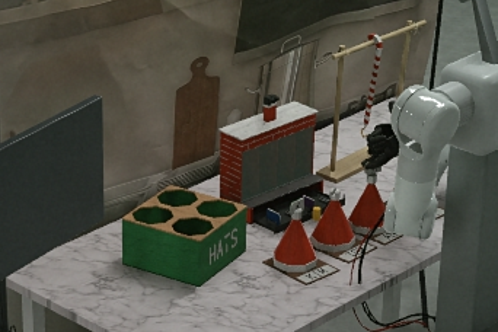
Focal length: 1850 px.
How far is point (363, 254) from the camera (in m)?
4.468
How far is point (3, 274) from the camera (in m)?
3.926
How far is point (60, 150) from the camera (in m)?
3.967
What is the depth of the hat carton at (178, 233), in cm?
480.7
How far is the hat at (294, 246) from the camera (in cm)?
454.9
